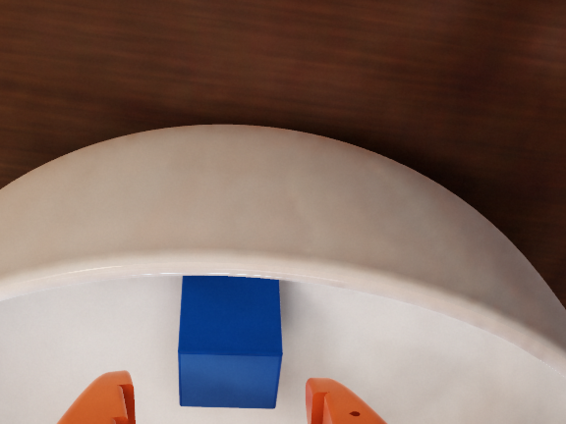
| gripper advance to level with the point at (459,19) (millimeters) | 8 |
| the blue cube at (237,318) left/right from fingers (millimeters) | right: 4 |
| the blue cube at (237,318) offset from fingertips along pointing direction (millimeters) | 8 |
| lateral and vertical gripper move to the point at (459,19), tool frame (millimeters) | right: 38, up: 64 |
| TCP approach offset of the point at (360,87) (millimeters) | 13 |
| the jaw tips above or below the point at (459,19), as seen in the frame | below |
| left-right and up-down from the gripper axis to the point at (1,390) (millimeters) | left: 48, down: 20 |
